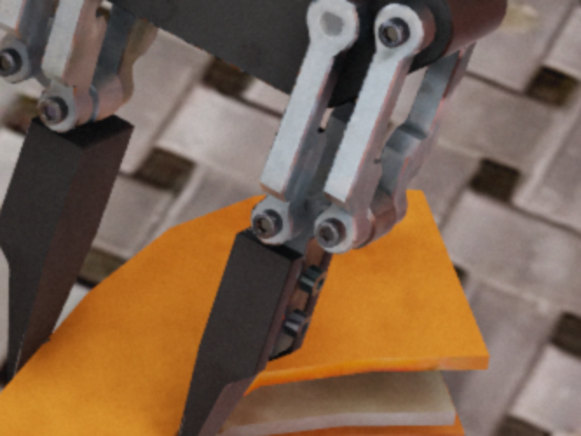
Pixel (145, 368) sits eighty-five centimetres from the camera.
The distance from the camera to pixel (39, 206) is eighty-three centimetres.
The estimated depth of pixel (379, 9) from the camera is seventy-eight centimetres.
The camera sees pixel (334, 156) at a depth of eighty-one centimetres.
